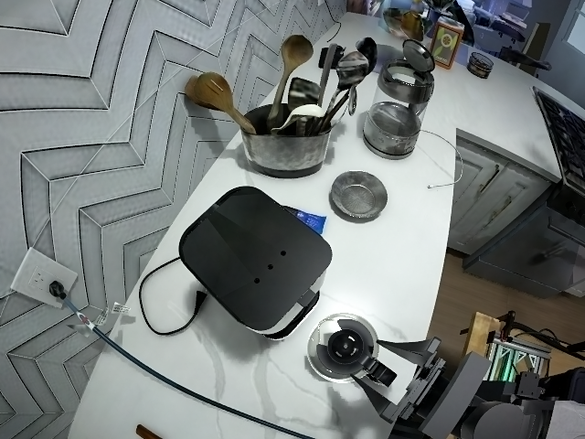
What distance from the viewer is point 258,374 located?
1.511 feet

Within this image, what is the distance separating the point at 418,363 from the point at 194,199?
1.977 feet

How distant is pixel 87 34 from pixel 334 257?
61.0 centimetres

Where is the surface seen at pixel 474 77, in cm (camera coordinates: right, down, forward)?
(84.2, -65.7, 93.5)

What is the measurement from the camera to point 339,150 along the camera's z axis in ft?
2.347

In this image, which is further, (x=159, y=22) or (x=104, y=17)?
(x=159, y=22)

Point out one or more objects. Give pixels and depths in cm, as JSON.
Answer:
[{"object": "socket", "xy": [27, 279], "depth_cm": 27.1}, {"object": "metal bowl", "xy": [359, 193], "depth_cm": 64.5}, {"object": "black coffee maker", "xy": [235, 241], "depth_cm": 31.9}, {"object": "cabinet door", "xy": [511, 200], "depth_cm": 87.1}, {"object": "electric kettle", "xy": [395, 133], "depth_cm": 61.6}, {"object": "glass coffee pot", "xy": [342, 339], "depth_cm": 39.7}]

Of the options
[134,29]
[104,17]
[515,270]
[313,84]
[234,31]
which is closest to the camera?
[104,17]

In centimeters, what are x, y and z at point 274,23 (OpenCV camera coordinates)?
(-5.5, -60.8, 68.9)

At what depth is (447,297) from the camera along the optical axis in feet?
4.485

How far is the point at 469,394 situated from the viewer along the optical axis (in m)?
0.174

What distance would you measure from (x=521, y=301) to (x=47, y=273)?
2201 millimetres

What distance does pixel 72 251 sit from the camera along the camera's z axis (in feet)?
1.183

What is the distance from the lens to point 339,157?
27.66 inches

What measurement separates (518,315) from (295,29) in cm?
200.7

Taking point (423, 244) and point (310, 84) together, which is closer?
point (310, 84)

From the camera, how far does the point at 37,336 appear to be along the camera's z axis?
29.6 cm

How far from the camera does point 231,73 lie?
0.621 metres
